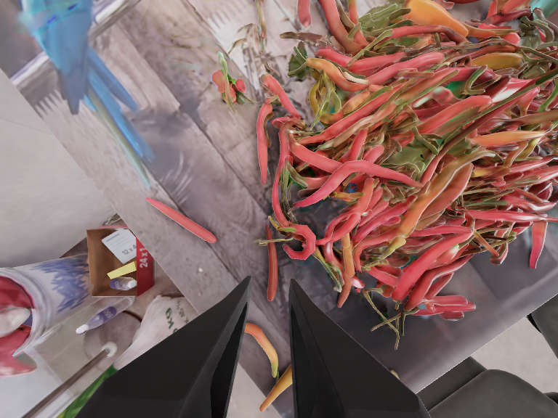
distance from the red chili @ (272, 255) to the white bucket @ (50, 294) (centimeters)? No need to be exact.
105 centimetres
Point (354, 136) nearer to the lens than the white bucket @ (50, 294)?
yes
Does the camera see point (217, 379) at a greater distance than point (509, 175)?
no
In terms of distance from the camera, by what margin does point (542, 242) exceed point (462, 83) (centimeters)? No need to be exact.
4 centimetres
From point (371, 63), how far is point (314, 144) (centimeters)? No need to be exact.
7 centimetres
Work out how far the red chili @ (272, 255) is from the camera's viewpoint. Report lengths in centimeters. No need to be exact.
14 centimetres
